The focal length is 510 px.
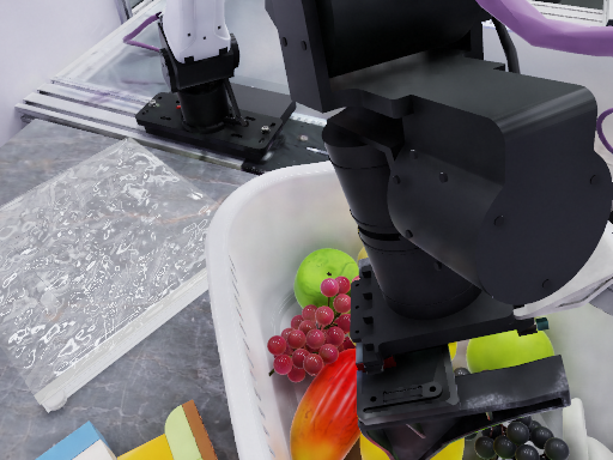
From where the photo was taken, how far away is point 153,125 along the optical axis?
2.264 feet

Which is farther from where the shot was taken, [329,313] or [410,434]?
[329,313]

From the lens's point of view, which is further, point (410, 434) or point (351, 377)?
point (351, 377)

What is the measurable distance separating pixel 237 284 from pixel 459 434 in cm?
18.5

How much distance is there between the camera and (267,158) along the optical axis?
2.209 feet

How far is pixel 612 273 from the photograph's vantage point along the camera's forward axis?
0.228 metres

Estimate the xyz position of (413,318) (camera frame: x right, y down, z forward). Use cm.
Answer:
(5.6, 4.6, 26.6)

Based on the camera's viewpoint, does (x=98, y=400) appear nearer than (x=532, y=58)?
Yes

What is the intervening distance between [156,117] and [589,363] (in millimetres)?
581

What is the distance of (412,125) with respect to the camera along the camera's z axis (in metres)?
0.184

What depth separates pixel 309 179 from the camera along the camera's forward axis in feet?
1.434

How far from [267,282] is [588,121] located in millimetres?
368

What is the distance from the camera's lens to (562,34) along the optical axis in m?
0.124

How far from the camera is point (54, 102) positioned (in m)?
0.775

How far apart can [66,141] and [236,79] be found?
0.877 feet

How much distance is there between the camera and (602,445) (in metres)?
0.376

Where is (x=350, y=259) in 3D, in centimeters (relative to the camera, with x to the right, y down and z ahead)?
(4.1, 2.8, 48.0)
